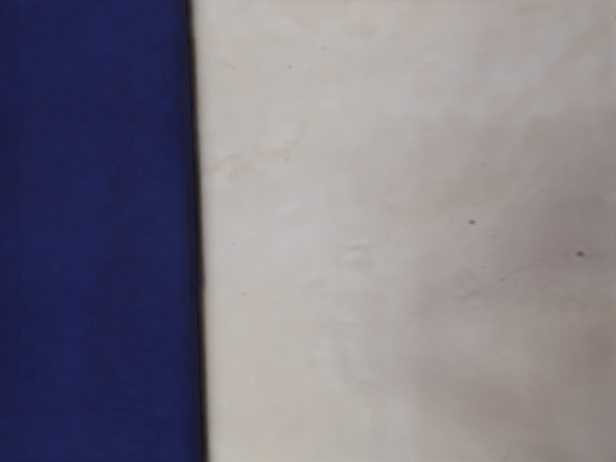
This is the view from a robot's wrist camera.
Q1. Please compute the straight-line distance between the point at (x=68, y=97) and the point at (x=29, y=266). [inches] Return JSON.
A1. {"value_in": 2.3}

Q2. Please compute the straight-line distance between the point at (x=110, y=41) and the point at (x=243, y=181). [inches] Return JSON.
A2. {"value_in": 2.6}

Q3. Please compute the straight-line distance between the point at (x=194, y=75) and the point at (x=187, y=141). [inches] Return JSON.
A3. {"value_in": 0.9}

Q4. Verify: the point at (x=29, y=266) has smaller depth from the camera than the point at (x=243, y=181). Return JSON.
A4. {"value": false}

Q5. Give me the range from the camera to the point at (x=110, y=41). [inches] Return JSON.
A5. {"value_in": 6.8}

